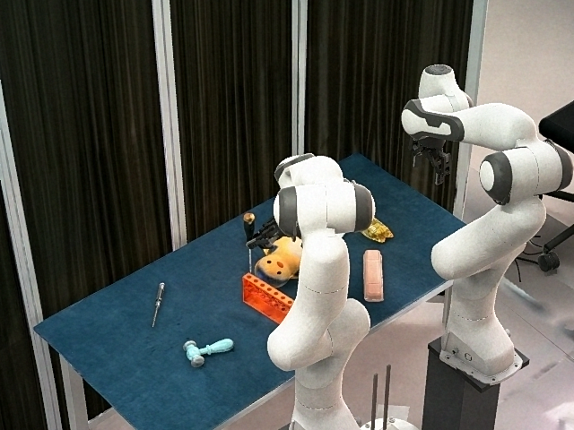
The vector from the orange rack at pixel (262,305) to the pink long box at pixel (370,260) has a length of 0.34 m.
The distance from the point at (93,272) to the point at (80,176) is 0.35 m.
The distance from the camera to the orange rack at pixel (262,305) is 3.70 m.
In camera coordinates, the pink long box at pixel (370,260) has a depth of 3.82 m.
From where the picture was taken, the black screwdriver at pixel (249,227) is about 3.54 m away.
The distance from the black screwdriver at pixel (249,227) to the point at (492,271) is 0.64 m.
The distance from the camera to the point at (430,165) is 4.29 m.
